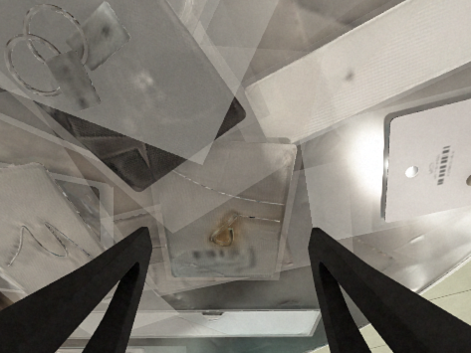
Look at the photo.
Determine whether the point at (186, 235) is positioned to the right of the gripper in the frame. no
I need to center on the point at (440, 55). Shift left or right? right
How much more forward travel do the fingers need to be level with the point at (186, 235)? 5 mm
